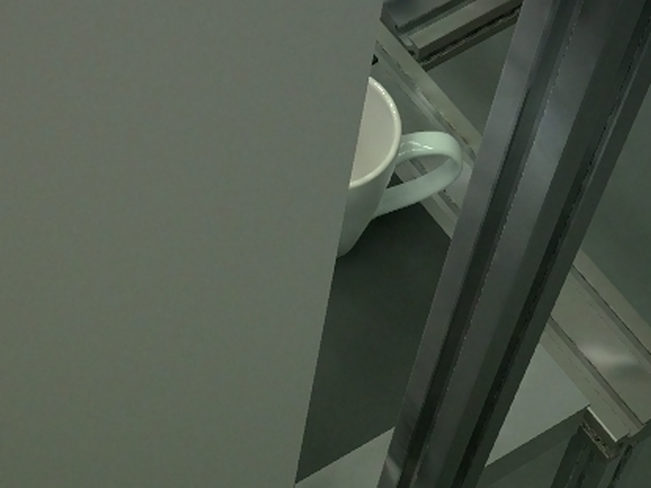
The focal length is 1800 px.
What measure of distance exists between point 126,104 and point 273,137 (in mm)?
65

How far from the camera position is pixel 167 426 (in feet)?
1.98

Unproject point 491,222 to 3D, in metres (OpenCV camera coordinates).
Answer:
(0.053, -0.007, 0.581)

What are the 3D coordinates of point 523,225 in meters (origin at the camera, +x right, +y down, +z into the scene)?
(0.060, -0.006, 0.547)

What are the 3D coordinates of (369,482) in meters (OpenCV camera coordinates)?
(0.022, 0.119, 0.897)

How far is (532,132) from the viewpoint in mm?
533

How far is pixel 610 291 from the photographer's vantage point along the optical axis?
0.97 meters

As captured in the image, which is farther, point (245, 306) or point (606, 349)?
point (606, 349)

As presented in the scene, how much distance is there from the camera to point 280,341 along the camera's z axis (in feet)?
1.97

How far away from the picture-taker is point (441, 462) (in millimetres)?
707

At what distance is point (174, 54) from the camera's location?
419 mm

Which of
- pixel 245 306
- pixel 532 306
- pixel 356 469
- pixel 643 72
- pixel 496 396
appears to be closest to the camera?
pixel 643 72

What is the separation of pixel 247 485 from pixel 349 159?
22.2cm

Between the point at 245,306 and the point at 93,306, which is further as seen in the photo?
the point at 245,306

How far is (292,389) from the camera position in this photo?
64.4cm

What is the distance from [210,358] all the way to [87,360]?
0.06m

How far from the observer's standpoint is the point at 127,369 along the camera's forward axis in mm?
548

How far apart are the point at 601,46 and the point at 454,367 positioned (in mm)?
234

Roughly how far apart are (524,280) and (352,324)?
1.217 ft

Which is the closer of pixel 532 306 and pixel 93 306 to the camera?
pixel 93 306

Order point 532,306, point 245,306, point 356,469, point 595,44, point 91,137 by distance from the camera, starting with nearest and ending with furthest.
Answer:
point 91,137 < point 595,44 < point 245,306 < point 532,306 < point 356,469

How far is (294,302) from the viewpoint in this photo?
58.0 centimetres

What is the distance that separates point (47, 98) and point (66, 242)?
6.7 centimetres
